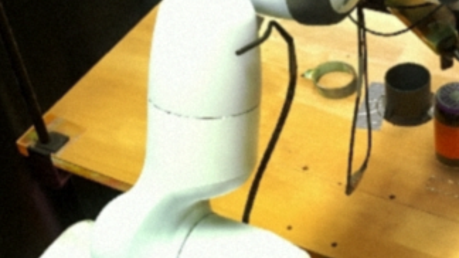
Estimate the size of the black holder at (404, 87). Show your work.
True size ~ 11.3 cm
Edge pixels: (407, 62), (407, 125)
Size in the image = 125 - 62 = 63 px
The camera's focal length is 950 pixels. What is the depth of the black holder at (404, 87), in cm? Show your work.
Depth = focal length * true size / size in the image = 950 * 11.3 / 63 = 170.4 cm
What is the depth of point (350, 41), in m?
1.832
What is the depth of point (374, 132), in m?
1.638
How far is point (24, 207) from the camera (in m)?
1.820
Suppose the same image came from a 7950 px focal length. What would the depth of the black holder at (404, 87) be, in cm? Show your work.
Depth = focal length * true size / size in the image = 7950 * 11.3 / 63 = 1426.0 cm
